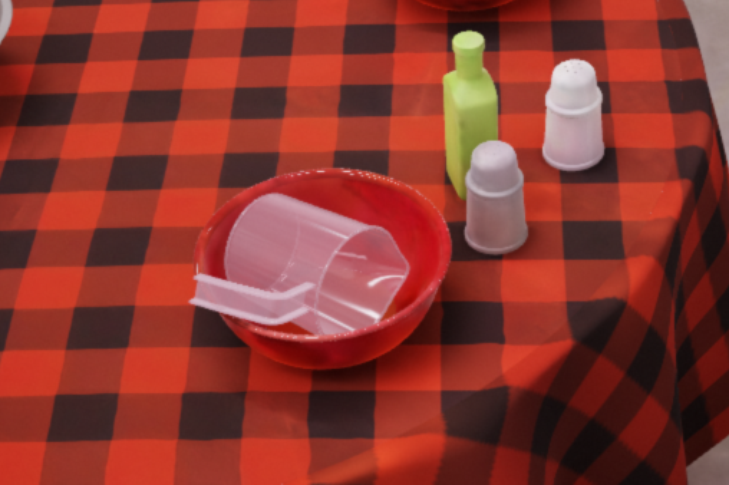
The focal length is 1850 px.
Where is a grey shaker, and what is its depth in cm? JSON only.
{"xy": [497, 192], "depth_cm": 119.6}
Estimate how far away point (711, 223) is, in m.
1.342
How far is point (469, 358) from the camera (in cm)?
115.3
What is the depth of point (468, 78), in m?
1.219
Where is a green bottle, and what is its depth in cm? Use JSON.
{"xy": [471, 114], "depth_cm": 122.3}
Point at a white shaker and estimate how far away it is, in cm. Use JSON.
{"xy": [574, 92], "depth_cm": 125.1}
